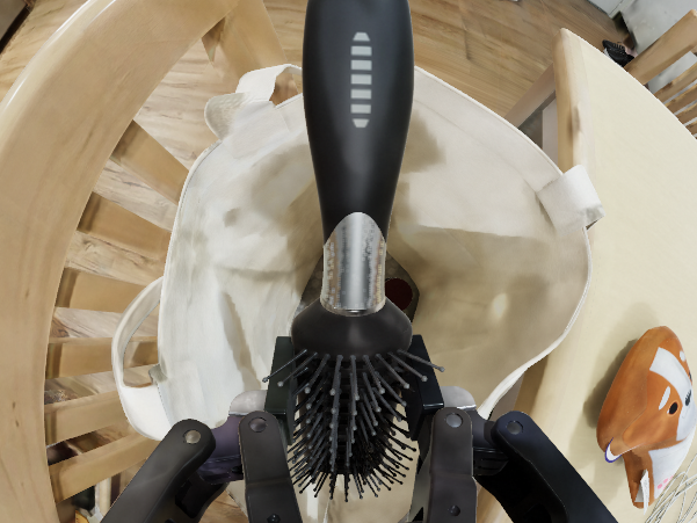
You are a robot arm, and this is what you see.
The wooden chair at column 633, row 71 vs the black hair brush at column 353, row 318: is the first one nearer the camera? Write 1 for yes and 0 for no. -> 0
Estimate depth: the point at column 299, row 240. Answer in a sentence. -> Its depth is about 37.8 centimeters.
What's the spatial distance between the black hair brush at column 353, row 318 and the wooden chair at column 633, row 71? Tell me briefly. -> ~64.4 centimeters
